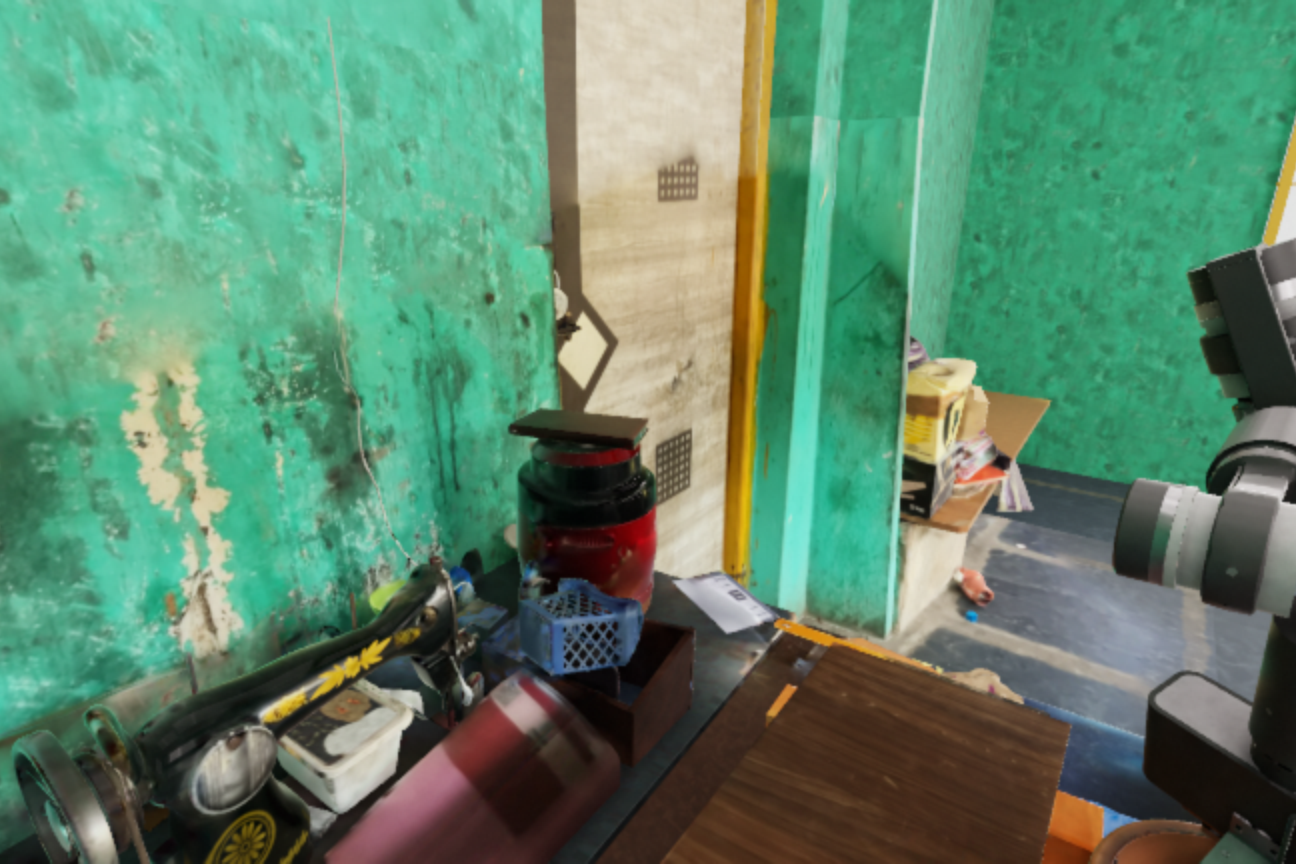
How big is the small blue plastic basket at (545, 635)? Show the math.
Physical size ≈ 13.5 cm
Edge pixels: (520, 629), (643, 622)
Size in the image = sqrt((643 - 520)^2 + (629 - 622)^2) = 123 px
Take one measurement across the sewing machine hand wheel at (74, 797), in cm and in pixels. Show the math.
Physical size ≈ 9.9 cm
Edge pixels: (22, 797), (154, 797)
Size in the image = 154 - 22 = 132 px
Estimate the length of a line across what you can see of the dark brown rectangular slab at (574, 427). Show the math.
Physical size ≈ 18.3 cm
Edge pixels: (515, 422), (645, 435)
Size in the image = sqrt((645 - 515)^2 + (435 - 422)^2) = 131 px
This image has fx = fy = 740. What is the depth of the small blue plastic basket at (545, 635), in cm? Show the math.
Distance from the camera = focal length * physical size / size in the image = 740 * 13.5 / 123 = 81.2 cm
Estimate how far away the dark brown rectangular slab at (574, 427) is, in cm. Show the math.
Distance from the camera = focal length * physical size / size in the image = 740 * 18.3 / 131 = 103.4 cm
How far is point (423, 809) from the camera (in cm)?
67.3
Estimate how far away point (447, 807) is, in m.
0.674
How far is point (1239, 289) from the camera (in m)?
0.574
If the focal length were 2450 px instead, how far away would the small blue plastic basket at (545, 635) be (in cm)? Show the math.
Distance from the camera = focal length * physical size / size in the image = 2450 * 13.5 / 123 = 268.9 cm
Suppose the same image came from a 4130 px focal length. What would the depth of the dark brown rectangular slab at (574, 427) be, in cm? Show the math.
Distance from the camera = focal length * physical size / size in the image = 4130 * 18.3 / 131 = 576.9 cm
